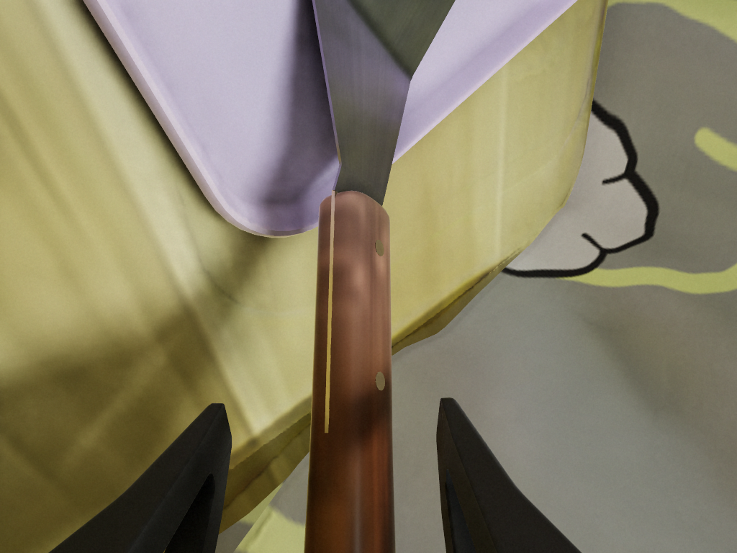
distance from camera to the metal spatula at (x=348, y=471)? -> 111 mm
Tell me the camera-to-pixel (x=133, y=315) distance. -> 151 mm
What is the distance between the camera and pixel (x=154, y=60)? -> 123 mm
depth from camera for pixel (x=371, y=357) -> 123 mm
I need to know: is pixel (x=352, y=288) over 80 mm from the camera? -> yes
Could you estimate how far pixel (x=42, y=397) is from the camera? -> 141 mm
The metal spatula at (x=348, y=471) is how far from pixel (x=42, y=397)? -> 89 mm
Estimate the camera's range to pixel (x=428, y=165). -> 222 mm
